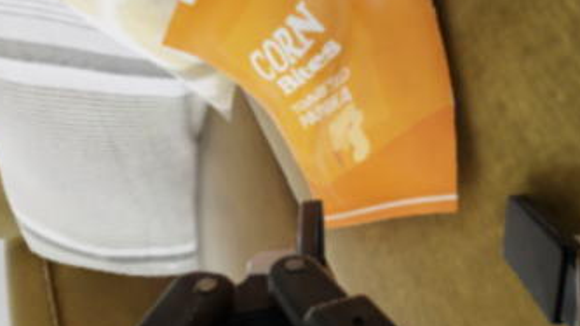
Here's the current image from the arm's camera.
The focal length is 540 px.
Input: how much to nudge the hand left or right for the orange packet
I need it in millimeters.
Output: 32mm left
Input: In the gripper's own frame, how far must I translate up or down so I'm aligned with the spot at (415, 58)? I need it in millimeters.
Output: 46mm up
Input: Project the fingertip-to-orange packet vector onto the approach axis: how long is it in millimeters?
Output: 72mm
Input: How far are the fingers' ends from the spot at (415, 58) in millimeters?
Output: 59mm
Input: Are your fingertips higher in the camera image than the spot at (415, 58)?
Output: no
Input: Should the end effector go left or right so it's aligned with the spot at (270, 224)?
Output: left
